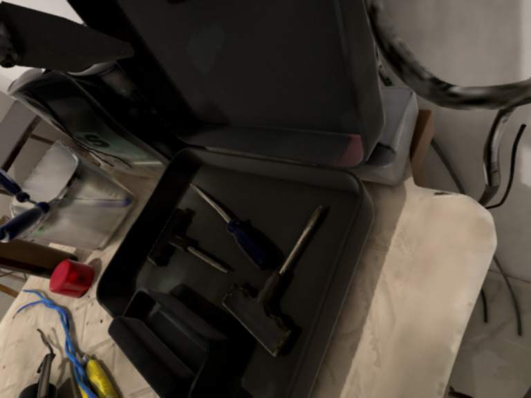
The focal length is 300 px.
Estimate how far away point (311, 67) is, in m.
0.262
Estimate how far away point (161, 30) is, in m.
0.337
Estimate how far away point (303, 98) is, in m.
0.297
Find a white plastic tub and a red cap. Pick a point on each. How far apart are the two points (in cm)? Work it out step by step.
White plastic tub: pixel (88, 194), depth ~ 46.9 cm
Red cap: pixel (79, 275), depth ~ 48.2 cm
Offset in the image plane ~ 13.3 cm
Depth offset = 48.2 - 46.9 = 1.3 cm
Distance = sqrt(offset in the image plane**2 + depth offset**2) = sqrt(13.3**2 + 1.3**2) = 13.4 cm
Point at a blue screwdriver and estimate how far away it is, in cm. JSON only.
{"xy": [26, 221], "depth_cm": 37.1}
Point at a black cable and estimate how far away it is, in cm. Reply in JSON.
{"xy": [447, 90], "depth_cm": 12.8}
